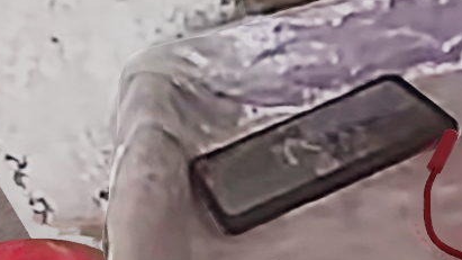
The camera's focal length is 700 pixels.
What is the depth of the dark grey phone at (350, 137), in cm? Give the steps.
True size ≈ 16.4 cm
Endpoints: (202, 202), (433, 101)
Size in the image = √((433 − 202)² + (202 − 101)²) = 252 px
Distance = focal length × true size / size in the image = 700 × 16.4 / 252 = 45.6 cm
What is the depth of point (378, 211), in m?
0.41
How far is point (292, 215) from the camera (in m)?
0.42
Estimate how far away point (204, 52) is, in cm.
50.7
